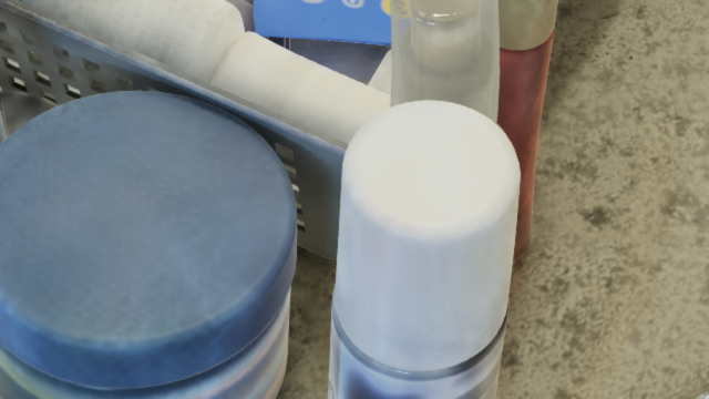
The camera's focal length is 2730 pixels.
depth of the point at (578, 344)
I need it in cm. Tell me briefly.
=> That's 63 cm.
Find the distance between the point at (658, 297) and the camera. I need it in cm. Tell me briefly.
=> Around 64 cm.
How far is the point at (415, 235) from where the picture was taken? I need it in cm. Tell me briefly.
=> Around 50 cm.
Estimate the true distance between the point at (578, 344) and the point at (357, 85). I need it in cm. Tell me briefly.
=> Roughly 8 cm in a straight line.
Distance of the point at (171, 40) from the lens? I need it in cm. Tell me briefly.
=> The point at (171, 40) sits about 62 cm away.
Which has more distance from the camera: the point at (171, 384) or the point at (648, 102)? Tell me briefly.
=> Looks like the point at (648, 102).
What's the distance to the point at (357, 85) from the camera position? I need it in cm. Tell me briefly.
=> About 62 cm from the camera.
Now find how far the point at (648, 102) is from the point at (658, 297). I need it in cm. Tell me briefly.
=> 6 cm
